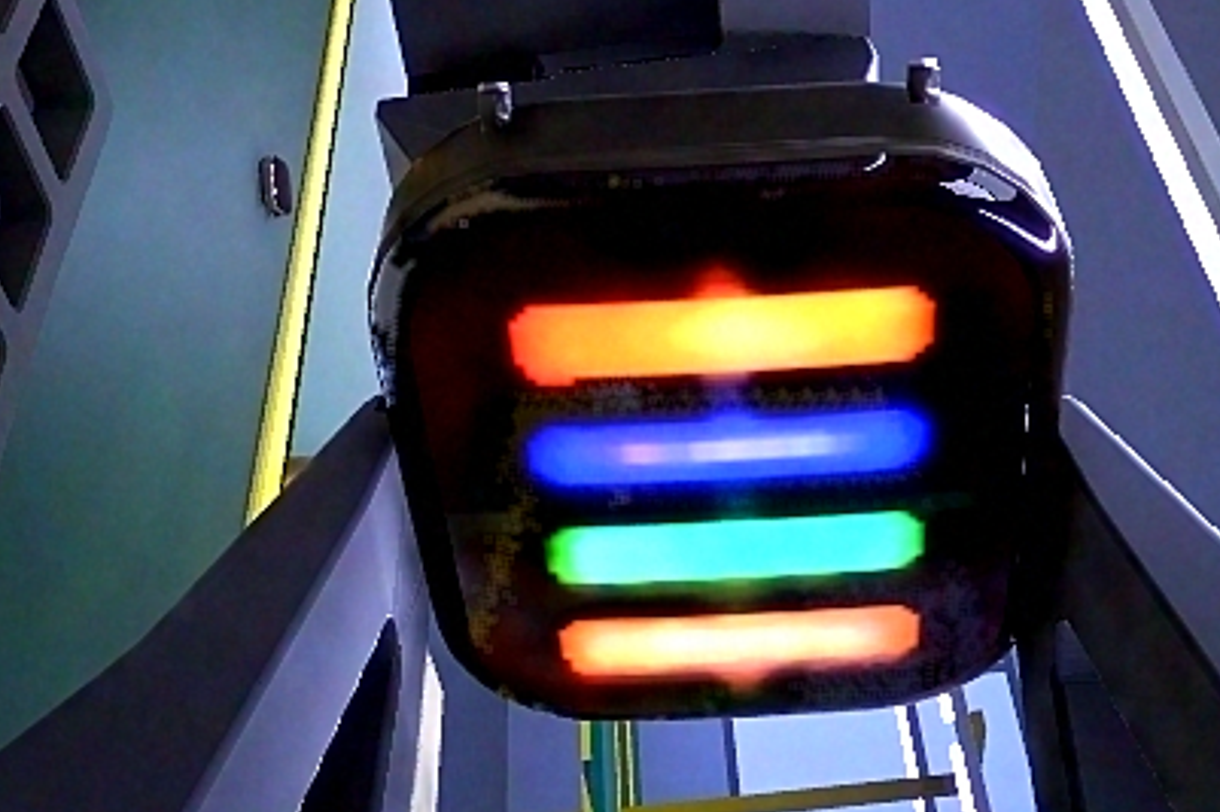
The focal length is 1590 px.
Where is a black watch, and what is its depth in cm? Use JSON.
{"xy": [801, 409], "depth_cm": 9.3}
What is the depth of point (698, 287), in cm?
8.8
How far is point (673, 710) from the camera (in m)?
0.11
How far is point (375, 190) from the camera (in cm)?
158.6
